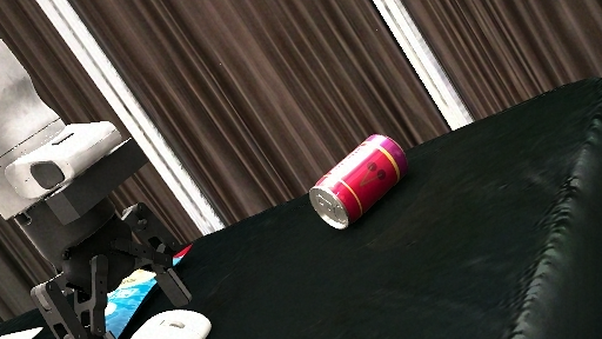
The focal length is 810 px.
Hey, which is nearer the camera, the red drink can at pixel (379, 174) or point (32, 183)?
Answer: Point (32, 183)
Point (31, 220) — depth?
Answer: 685 mm
What's the spatial distance between point (32, 183) and the red drink can at pixel (379, 174)?
Answer: 306 mm
Along the viewing direction, how far away is point (124, 145)?
Answer: 680 mm
Please tell me the depth of point (178, 288) as seen from the camera.
Answer: 761 mm
